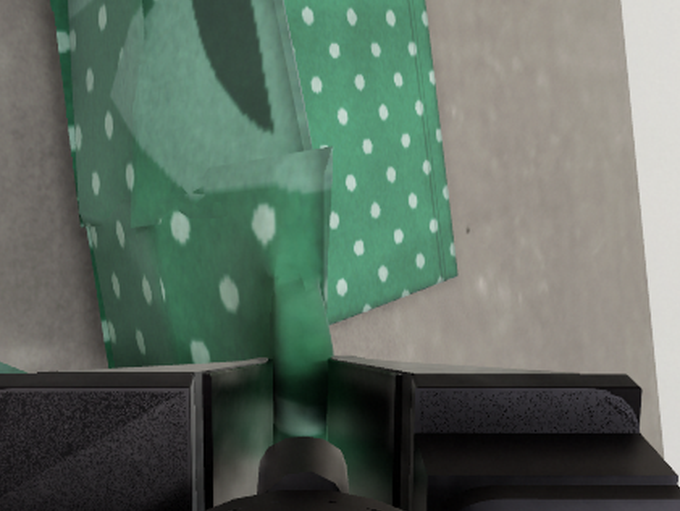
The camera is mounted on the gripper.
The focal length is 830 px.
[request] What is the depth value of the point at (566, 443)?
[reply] 107 mm
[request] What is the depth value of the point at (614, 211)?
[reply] 718 mm
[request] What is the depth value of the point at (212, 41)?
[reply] 221 mm
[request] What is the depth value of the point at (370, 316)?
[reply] 470 mm
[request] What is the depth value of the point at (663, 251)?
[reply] 760 mm
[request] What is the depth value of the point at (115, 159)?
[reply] 262 mm
